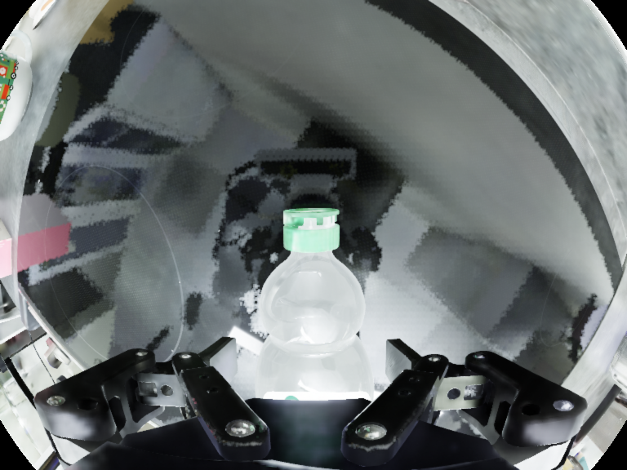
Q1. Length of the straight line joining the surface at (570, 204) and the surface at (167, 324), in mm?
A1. It comes to 398 mm.

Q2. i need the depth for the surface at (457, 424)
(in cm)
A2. It's about 20.3 cm away.

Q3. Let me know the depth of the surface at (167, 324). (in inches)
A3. Looks like 6.9 in.

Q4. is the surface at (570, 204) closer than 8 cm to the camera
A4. No

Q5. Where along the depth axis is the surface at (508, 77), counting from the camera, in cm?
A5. Looks like 13.9 cm.

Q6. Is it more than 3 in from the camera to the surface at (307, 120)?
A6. Yes

